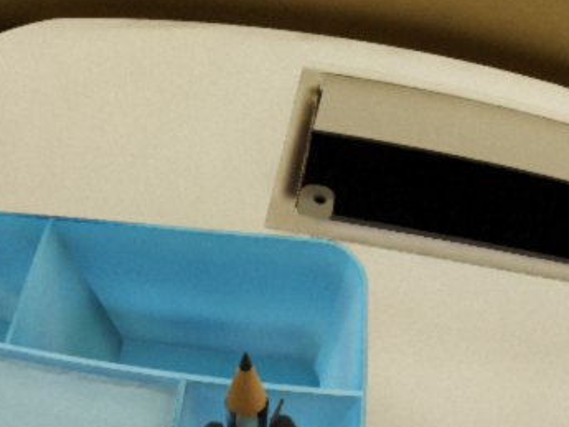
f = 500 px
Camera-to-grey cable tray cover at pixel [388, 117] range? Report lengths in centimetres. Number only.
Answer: 27.5
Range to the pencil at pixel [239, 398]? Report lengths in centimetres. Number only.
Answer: 7.6
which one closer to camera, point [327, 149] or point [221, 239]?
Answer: point [221, 239]
